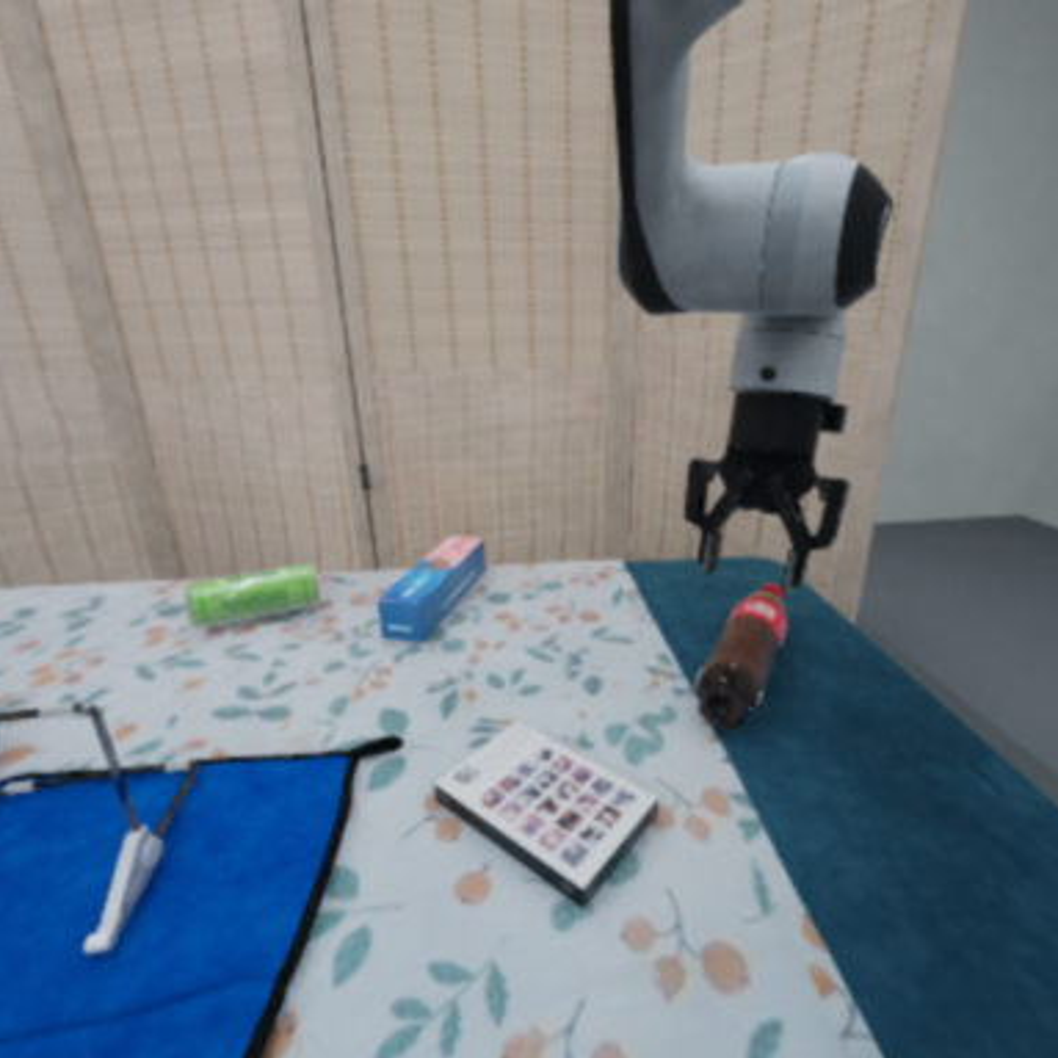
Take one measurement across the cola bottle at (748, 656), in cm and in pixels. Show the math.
Actual size: about 5.3 cm
Edges: (718, 641), (770, 667)
Size in pixels = sqrt((770 - 718)^2 + (667 - 641)^2) = 58 px
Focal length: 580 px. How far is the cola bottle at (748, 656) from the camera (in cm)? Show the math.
Distance = focal length * actual size / size in pixels = 580 * 5.3 / 58 = 53.0 cm
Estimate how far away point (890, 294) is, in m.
0.699
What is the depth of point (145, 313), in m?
0.991
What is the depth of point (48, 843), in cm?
40.4
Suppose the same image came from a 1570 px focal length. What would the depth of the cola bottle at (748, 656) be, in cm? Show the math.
Distance = focal length * actual size / size in pixels = 1570 * 5.3 / 58 = 143.5 cm
